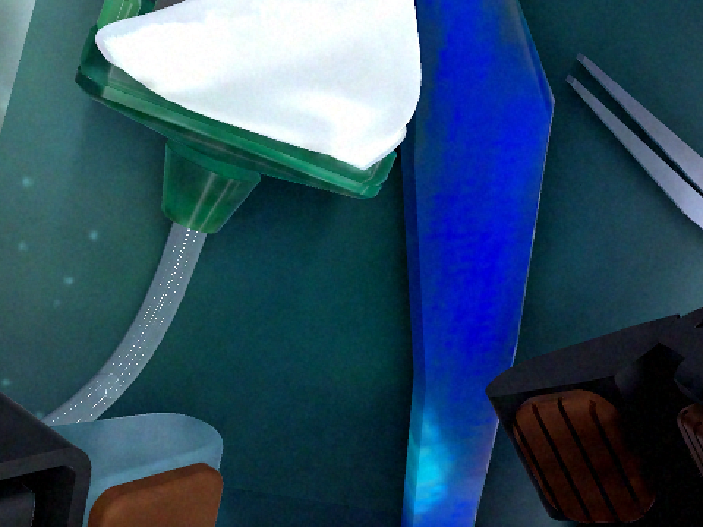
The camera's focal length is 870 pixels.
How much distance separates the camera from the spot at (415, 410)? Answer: Around 17.2 centimeters.
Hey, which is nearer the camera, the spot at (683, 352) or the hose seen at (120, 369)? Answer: Looks like the spot at (683, 352).
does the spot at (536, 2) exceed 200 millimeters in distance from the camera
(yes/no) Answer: no
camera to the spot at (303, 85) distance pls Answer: Its depth is about 10.3 centimeters.
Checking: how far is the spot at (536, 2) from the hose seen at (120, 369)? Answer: approx 9.0 centimeters
